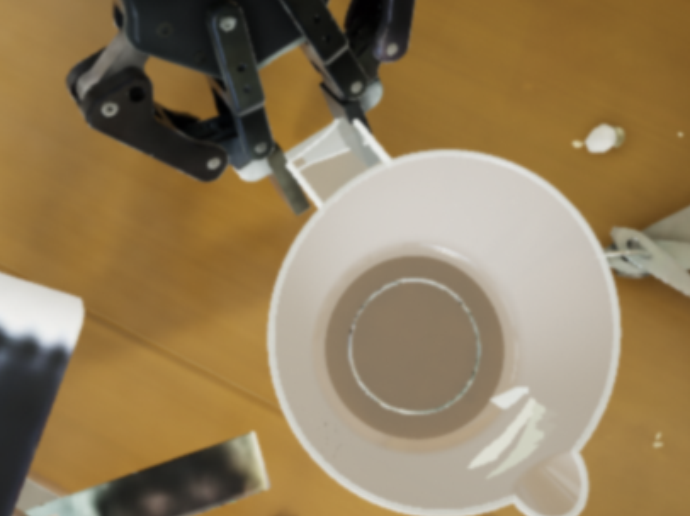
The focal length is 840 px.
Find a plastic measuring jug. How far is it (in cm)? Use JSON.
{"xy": [485, 387], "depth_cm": 41.6}
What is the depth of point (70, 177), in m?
0.448
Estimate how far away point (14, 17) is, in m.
0.471
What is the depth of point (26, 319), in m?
0.191
